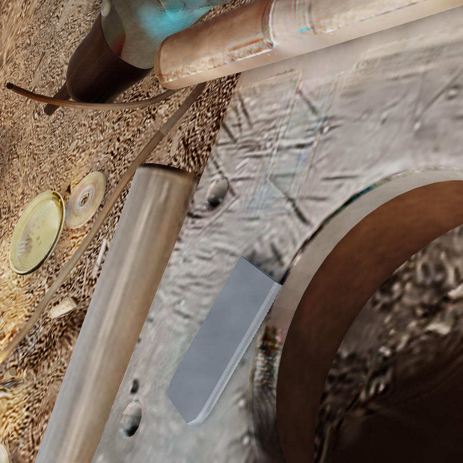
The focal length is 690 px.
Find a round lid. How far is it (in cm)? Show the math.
Position in the image: (50, 210)
Endpoints: (18, 274), (56, 191)
Apparent span = √((56 − 18)² + (274 − 191)²) = 91 px
Actual span ≈ 8.8 cm
Depth = focal length × actual span / apparent span = 690 × 8.8 / 91 = 66.7 cm
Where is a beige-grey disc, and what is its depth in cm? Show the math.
Position in the image: (98, 189)
Endpoints: (71, 228), (99, 171)
Apparent span = √((99 − 71)² + (228 − 171)²) = 64 px
Actual span ≈ 5.9 cm
Depth = focal length × actual span / apparent span = 690 × 5.9 / 64 = 63.6 cm
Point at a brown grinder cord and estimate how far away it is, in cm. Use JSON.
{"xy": [161, 132], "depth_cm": 47.9}
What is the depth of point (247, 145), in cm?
31.4
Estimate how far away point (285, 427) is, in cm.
26.6
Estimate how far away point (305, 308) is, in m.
0.281
